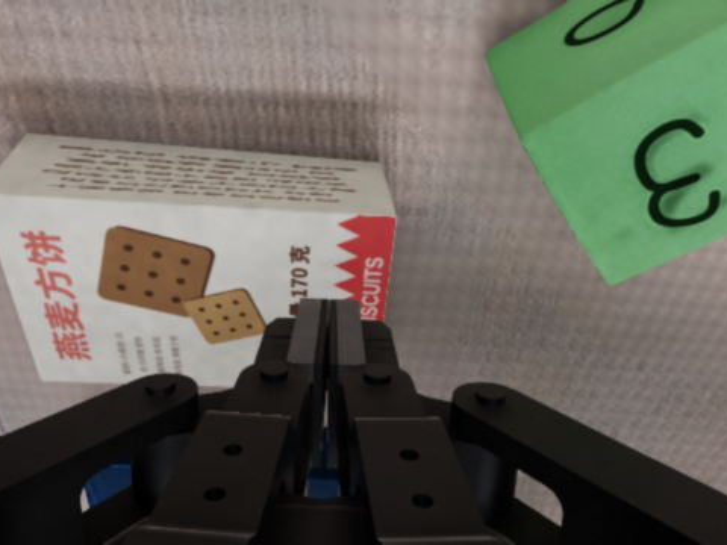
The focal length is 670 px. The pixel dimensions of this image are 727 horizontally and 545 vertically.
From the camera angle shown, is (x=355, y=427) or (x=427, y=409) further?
(x=427, y=409)

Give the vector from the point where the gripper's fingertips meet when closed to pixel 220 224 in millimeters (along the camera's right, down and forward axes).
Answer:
(-43, -35, 83)

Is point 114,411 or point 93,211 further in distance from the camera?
point 93,211

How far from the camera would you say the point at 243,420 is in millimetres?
90

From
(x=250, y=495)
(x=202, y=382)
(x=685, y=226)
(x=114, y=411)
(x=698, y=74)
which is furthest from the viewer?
(x=202, y=382)

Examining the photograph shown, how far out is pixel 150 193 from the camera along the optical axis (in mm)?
237

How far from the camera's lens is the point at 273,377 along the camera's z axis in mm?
111

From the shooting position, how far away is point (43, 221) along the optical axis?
0.23m

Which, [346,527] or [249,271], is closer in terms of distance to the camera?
[346,527]

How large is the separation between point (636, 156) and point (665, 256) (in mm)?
41

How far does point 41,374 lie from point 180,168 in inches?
4.52

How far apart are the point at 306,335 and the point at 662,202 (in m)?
0.13

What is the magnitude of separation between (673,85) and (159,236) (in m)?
0.17

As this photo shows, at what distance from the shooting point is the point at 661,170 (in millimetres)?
201

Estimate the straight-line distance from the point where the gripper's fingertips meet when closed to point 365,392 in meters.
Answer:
0.04

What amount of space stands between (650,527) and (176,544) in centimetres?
5.7

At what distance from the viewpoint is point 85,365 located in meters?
0.28

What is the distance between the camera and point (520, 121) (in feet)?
0.66

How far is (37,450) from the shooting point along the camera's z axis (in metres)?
0.09

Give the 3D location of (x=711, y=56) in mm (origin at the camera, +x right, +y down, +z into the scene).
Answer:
(90, -56, 180)

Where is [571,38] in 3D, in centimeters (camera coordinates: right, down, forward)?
(6.5, -7.4, 21.6)

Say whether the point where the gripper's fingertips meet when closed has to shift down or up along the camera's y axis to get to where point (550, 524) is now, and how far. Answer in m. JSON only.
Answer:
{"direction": "down", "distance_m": 0.023}

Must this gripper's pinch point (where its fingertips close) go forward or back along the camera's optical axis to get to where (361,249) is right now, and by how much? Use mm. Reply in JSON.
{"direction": "forward", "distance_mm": 90}

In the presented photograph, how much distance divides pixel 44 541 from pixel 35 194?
0.17 m

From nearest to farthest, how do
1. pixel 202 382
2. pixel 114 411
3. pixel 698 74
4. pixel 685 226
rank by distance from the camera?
pixel 114 411, pixel 698 74, pixel 685 226, pixel 202 382

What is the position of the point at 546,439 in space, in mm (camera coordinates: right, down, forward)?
(26, 24, 99)

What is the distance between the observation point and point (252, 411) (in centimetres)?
10.2
